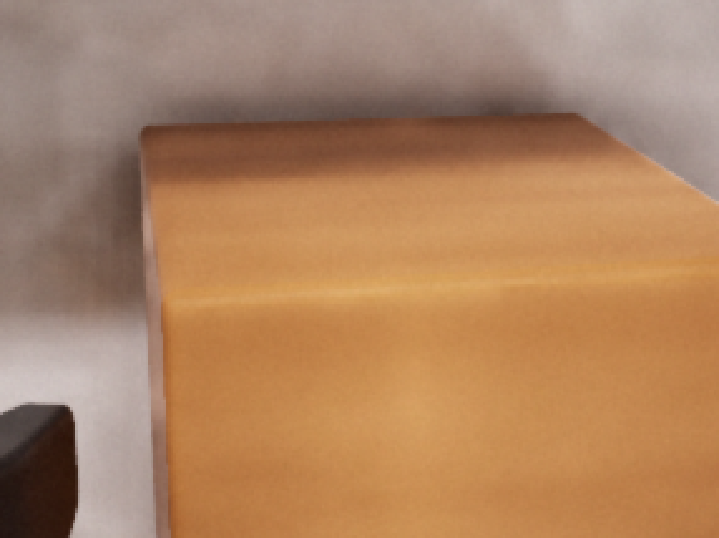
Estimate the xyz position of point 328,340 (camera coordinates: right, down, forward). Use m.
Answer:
(-0.002, 0.005, 0.087)

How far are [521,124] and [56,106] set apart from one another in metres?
0.049

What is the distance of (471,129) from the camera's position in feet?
0.424

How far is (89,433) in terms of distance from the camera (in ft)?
0.462

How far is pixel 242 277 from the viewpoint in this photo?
87 millimetres

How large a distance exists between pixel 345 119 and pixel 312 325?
0.050 meters

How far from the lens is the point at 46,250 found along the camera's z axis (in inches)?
5.20

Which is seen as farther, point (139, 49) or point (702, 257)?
point (139, 49)

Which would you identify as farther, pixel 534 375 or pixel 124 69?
pixel 124 69

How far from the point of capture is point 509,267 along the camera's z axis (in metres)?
0.090

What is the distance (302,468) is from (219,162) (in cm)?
3.6

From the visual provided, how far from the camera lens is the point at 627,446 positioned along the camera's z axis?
0.314 feet

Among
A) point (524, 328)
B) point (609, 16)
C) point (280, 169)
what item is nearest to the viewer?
point (524, 328)

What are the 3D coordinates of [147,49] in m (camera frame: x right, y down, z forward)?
(-0.022, -0.023, 0.126)

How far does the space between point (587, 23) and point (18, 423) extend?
7.5 cm

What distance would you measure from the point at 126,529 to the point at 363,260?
6.9 cm

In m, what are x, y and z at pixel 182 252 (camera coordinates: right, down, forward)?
(-0.013, -0.001, 0.092)

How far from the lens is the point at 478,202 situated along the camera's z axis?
0.105 meters

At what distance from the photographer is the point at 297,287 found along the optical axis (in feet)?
0.282

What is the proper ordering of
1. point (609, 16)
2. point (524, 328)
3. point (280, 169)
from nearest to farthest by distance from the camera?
1. point (524, 328)
2. point (280, 169)
3. point (609, 16)

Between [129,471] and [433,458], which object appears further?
[129,471]

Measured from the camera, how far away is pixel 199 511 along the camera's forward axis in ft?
0.295
